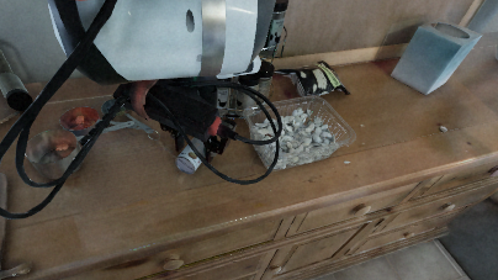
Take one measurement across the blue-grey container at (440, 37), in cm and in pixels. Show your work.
Actual size: about 13.8 cm
Opposite edges: (410, 40), (456, 67)
Size in pixels = sqrt((456 - 410)^2 + (67 - 40)^2) = 53 px
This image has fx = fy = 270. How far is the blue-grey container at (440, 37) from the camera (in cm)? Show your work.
Depth = focal length * actual size / size in pixels = 270 * 13.8 / 53 = 70.3 cm
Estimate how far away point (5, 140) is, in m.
0.169
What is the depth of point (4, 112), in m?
0.580
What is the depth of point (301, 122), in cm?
56.0
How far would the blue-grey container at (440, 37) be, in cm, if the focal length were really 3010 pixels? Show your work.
Depth = focal length * actual size / size in pixels = 3010 * 13.8 / 53 = 783.7 cm
